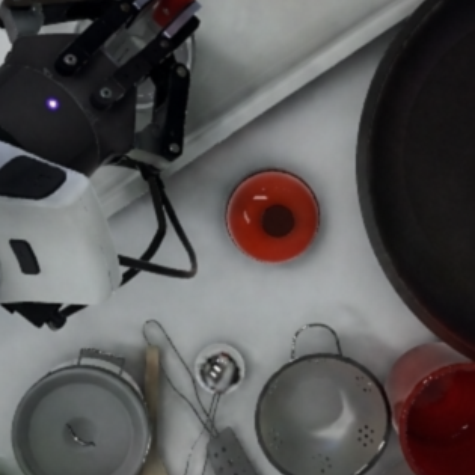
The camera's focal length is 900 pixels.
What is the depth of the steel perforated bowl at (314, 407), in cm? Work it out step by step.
Real size ≈ 9.7 cm
Edges: (282, 474), (360, 363)
Apparent size = √((360 - 282)² + (474 - 363)²) = 136 px
Distance from the camera = focal length · real size / apparent size = 900 · 9.7 / 136 = 64.2 cm
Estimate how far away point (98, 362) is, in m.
0.67
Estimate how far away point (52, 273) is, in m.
0.39
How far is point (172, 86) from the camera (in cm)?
49.9
